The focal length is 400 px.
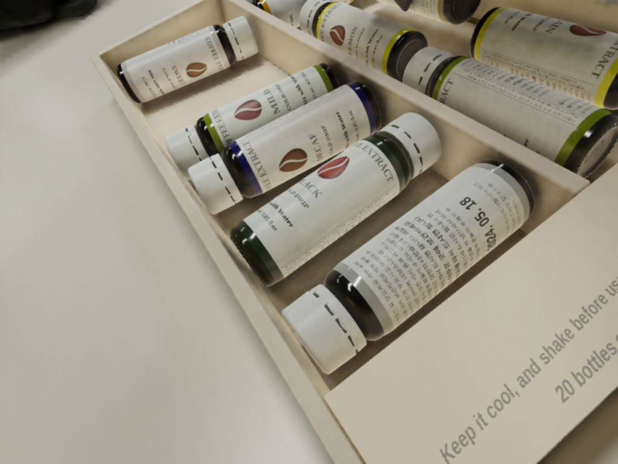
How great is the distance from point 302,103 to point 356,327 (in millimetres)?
104

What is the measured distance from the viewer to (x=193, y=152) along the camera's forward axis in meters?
0.17

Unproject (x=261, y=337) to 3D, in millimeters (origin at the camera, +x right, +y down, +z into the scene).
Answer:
(-12, 27, 102)

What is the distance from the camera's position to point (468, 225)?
10.8 centimetres

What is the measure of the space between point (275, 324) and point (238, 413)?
0.03 meters

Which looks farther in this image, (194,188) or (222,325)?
(194,188)

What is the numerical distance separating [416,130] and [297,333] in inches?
3.16

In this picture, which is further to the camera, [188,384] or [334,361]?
[188,384]

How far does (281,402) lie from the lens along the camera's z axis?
11.6 centimetres

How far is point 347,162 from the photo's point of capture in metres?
0.13

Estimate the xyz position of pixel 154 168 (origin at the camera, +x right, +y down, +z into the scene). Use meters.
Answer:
(-0.078, -0.032, 0.200)

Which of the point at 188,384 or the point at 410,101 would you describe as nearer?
the point at 188,384

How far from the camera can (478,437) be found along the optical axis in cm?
7.8

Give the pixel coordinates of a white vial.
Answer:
[145, 75]

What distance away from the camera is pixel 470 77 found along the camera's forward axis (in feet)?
0.47

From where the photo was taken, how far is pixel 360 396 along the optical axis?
0.09 meters

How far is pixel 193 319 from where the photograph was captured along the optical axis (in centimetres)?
14.0

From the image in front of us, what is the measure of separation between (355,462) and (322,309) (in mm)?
35
